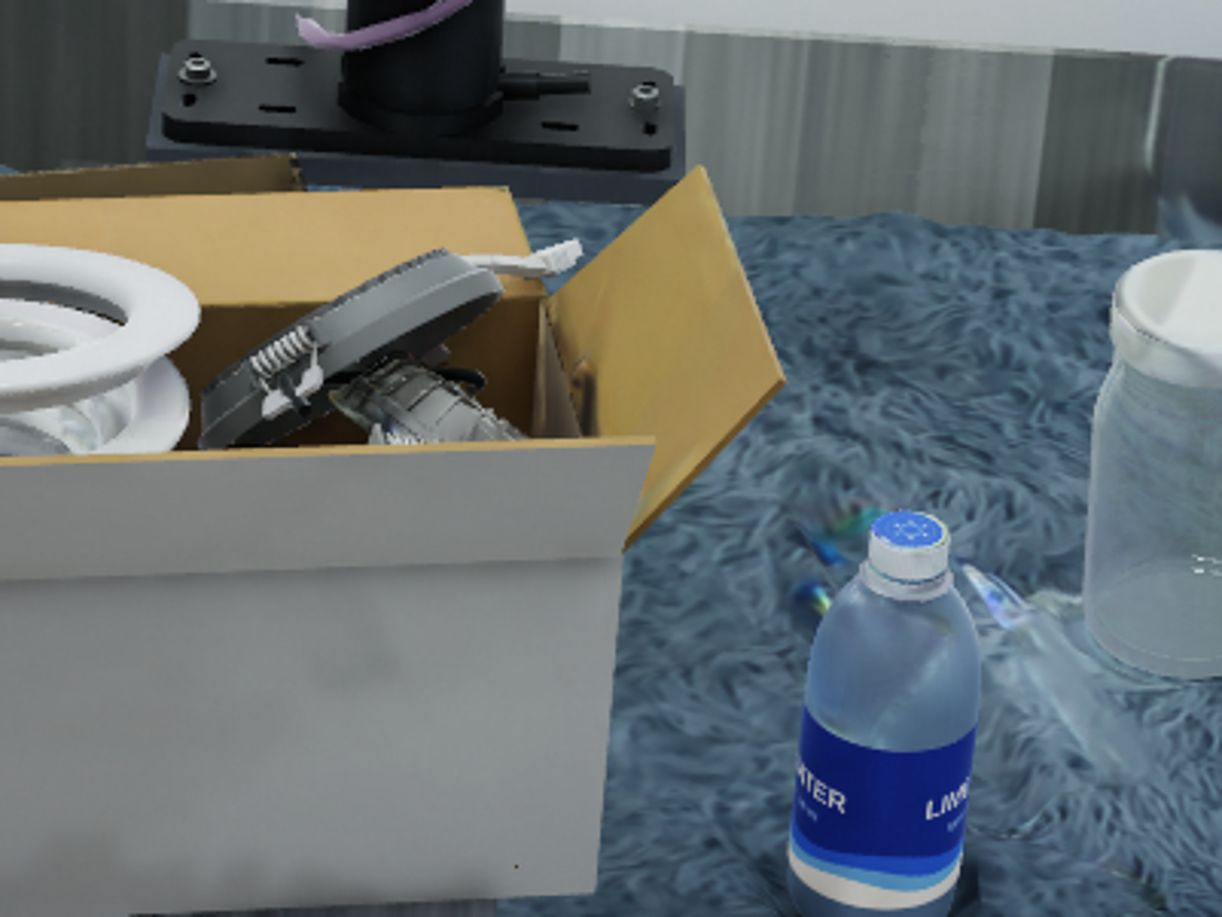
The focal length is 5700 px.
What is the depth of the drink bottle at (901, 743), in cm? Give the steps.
True size ~ 6.7 cm
Opposite edges: (801, 733), (975, 751)
Size in the image = sqrt((975 - 801)**2 + (751 - 733)**2) = 175 px
Depth = focal length * true size / size in the image = 5700 * 6.7 / 175 = 218.2 cm
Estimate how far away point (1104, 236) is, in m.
2.707
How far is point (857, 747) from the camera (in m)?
2.169
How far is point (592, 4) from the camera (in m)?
2.683
